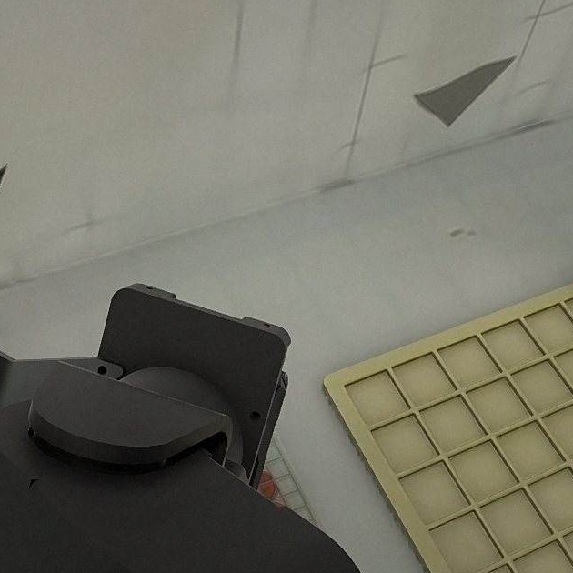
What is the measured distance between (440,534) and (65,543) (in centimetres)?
25.8

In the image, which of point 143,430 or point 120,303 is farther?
point 120,303

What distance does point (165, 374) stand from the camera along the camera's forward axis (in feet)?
0.974

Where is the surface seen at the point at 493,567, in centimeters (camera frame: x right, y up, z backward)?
(9.5, -12.9, -39.7)

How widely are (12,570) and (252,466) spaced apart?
0.118m

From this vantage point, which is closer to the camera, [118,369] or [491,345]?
[118,369]

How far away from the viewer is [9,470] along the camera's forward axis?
0.666 ft

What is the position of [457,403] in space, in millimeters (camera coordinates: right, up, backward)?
(90, -61, -449)

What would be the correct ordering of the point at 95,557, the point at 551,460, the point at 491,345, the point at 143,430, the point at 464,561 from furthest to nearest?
the point at 491,345 > the point at 551,460 > the point at 464,561 > the point at 143,430 > the point at 95,557

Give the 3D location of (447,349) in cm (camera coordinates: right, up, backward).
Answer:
(8.8, -3.4, -46.8)

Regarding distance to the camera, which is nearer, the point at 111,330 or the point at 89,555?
the point at 89,555

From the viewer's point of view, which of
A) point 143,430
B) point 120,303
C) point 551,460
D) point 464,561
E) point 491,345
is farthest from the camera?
point 491,345

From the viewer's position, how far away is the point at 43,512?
7.59 inches

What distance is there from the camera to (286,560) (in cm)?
19.4

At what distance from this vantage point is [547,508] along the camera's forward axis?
1.373 ft

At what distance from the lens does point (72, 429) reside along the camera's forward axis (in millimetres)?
209

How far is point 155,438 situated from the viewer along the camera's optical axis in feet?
0.713

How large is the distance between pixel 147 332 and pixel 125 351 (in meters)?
0.011

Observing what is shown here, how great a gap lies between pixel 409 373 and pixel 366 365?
2.3 cm

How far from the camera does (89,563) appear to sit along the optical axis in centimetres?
18.1

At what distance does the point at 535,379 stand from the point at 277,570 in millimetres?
304

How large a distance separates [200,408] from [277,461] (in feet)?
0.604

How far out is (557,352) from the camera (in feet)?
1.541
